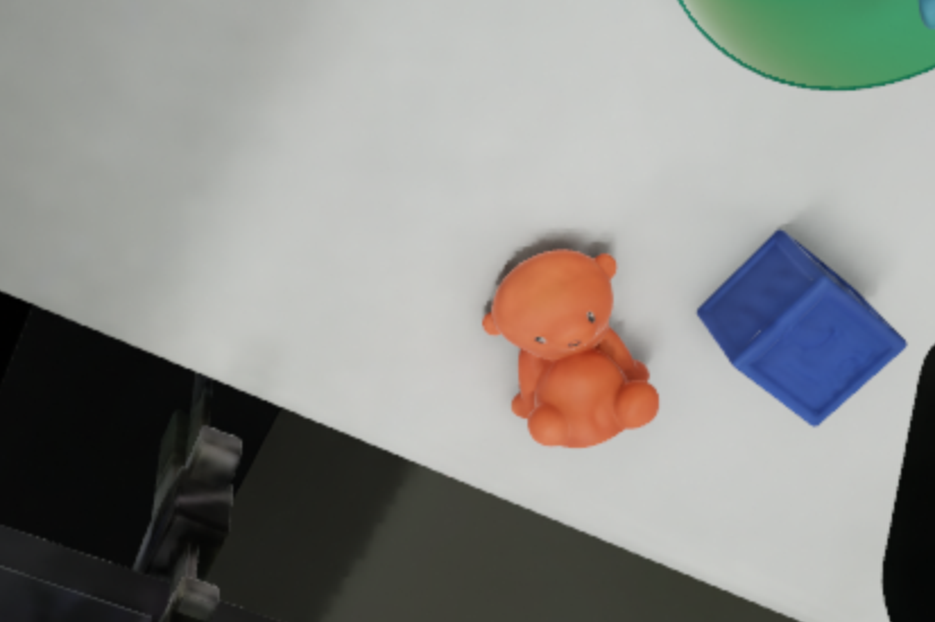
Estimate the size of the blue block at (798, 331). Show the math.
Real size ~ 7.4 cm
Opposite edges: (736, 269), (857, 391)
Size in the image = sqrt((857 - 736)**2 + (391 - 269)**2) = 172 px
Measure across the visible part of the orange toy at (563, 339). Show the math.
Real size ~ 8.8 cm
Opposite edges: (536, 255), (598, 442)
Size in the image = sqrt((598 - 536)**2 + (442 - 255)**2) = 197 px
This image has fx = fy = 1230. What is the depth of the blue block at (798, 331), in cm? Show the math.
Depth = focal length * real size / size in the image = 1230 * 7.4 / 172 = 52.9 cm
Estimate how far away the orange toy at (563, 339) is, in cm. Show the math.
Depth = focal length * real size / size in the image = 1230 * 8.8 / 197 = 54.9 cm
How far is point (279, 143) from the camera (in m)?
0.530
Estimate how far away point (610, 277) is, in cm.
54.2
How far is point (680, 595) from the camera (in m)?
1.425
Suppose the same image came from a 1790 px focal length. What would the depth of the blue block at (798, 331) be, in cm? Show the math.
Depth = focal length * real size / size in the image = 1790 * 7.4 / 172 = 77.0 cm
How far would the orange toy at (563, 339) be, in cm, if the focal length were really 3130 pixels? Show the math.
Depth = focal length * real size / size in the image = 3130 * 8.8 / 197 = 139.8 cm
